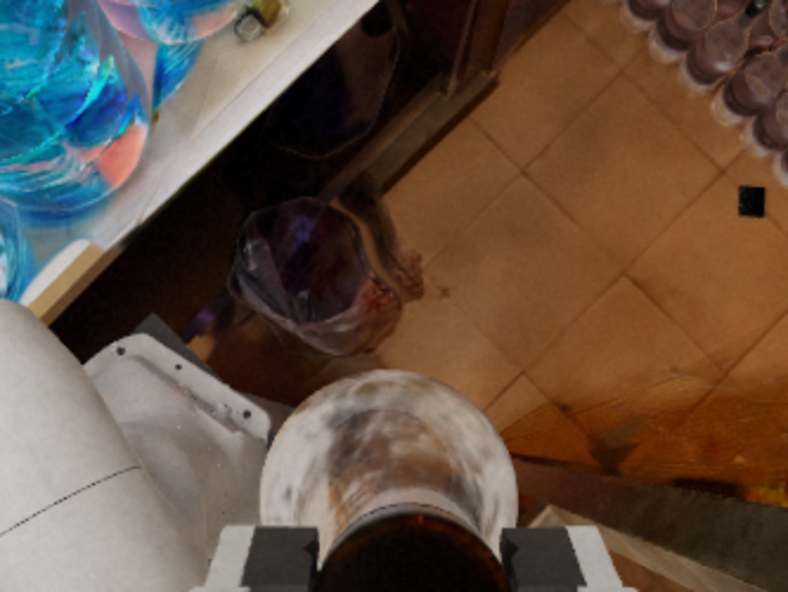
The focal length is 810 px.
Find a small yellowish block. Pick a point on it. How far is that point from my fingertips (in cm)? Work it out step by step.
Where the fingertips would meet: pixel (408, 556), depth ≈ 13.2 cm
Small yellowish block: pixel (270, 8), depth ≈ 102.6 cm
Forward = object depth - fingertip depth = 102.6 - 13.2 = 89.4 cm
Right of the fingertips ≈ -15.0 cm
Down from the fingertips ≈ -50.2 cm
Distance = √(forward² + right² + down²) = √(89.4² + (-15.0)² + (-50.2)²) = 103.6 cm
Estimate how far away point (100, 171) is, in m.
0.950
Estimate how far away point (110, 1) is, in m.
0.951
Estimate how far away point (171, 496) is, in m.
0.487
